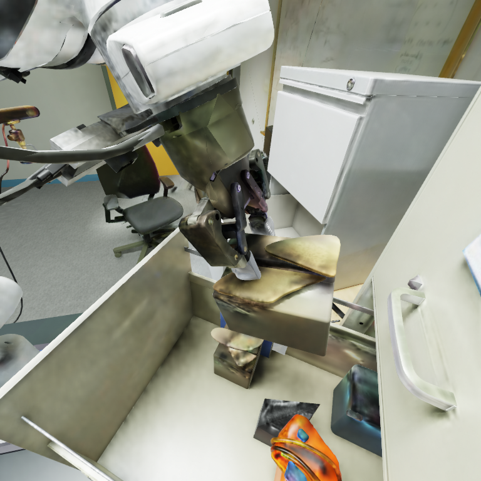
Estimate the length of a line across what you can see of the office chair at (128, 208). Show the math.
Real size ≈ 57.2 cm
Edges: (105, 217), (167, 195)
Size in pixels = √((167 − 105)² + (217 − 195)²) = 66 px
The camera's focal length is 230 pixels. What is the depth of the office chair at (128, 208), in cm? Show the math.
Depth = focal length × real size / size in pixels = 230 × 57.2 / 66 = 199.3 cm
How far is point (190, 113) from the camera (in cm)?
15.2
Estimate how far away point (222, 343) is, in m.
0.449
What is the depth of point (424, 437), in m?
0.157
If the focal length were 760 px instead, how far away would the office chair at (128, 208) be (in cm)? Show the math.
Depth = focal length × real size / size in pixels = 760 × 57.2 / 66 = 658.7 cm
